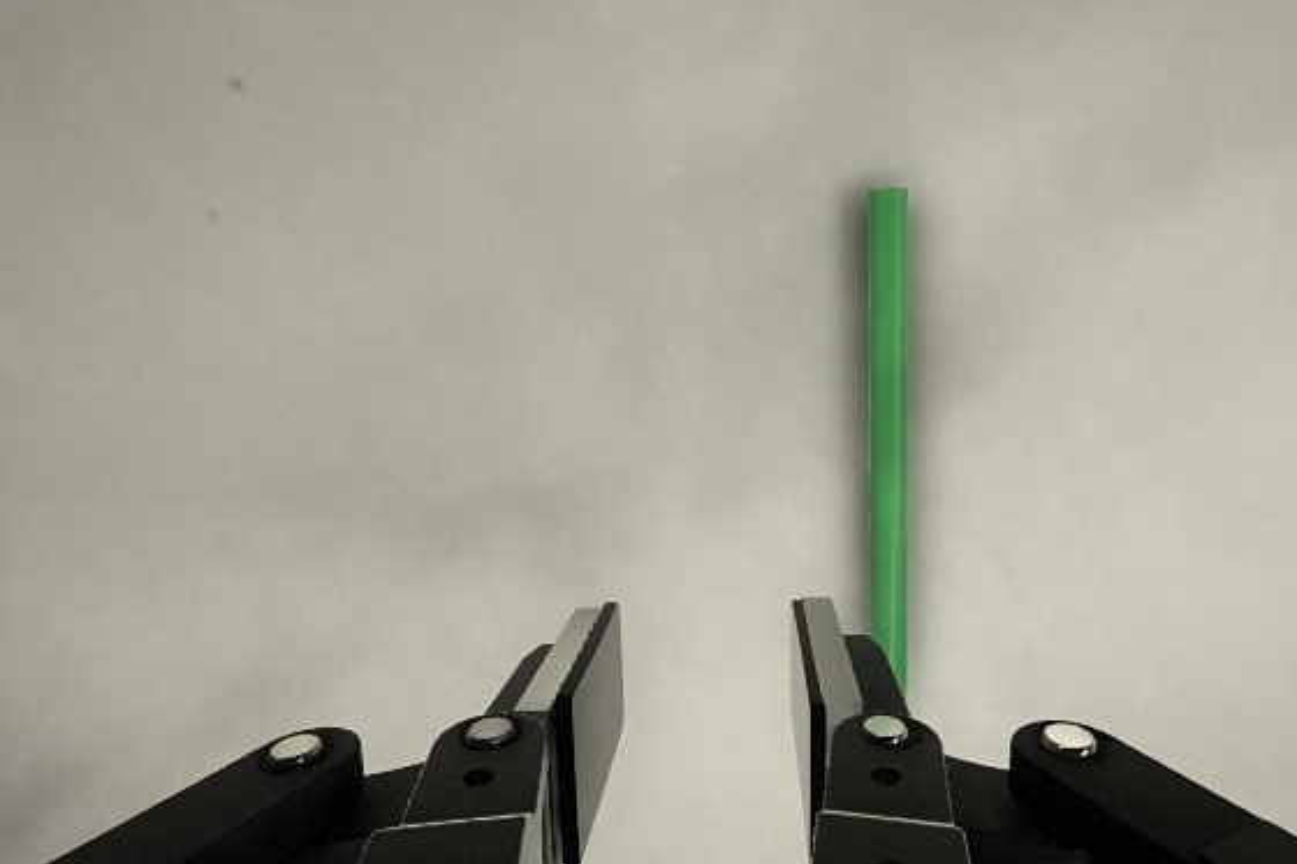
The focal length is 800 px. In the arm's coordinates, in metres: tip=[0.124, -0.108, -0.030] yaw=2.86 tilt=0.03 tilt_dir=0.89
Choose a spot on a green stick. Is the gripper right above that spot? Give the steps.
Green stick: at (890, 628)
Spot straight below the gripper: (718, 563)
Offset right in the image ≈ 0.038 m
Offset up in the image ≈ -0.011 m
Image right, in the arm's axes = (cos(yaw), sin(yaw)) = (cos(2.86), sin(2.86)) = (-0.961, 0.278)
Image up, in the arm's axes = (-sin(yaw), cos(yaw)) = (-0.278, -0.961)
Move = offset right · image right + offset up · image up = 0.038 · (-0.961, 0.278) + (-0.011) · (-0.278, -0.961) = (-0.033, 0.021) m
Target = tip + move = (0.124, -0.108) + (-0.033, 0.021) = (0.091, -0.087) m
Distance to move = √((-0.033)² + 0.021²) = 0.039 m
Lined up (within 0.02 m)? 0.039 ≥ 0.02, so no
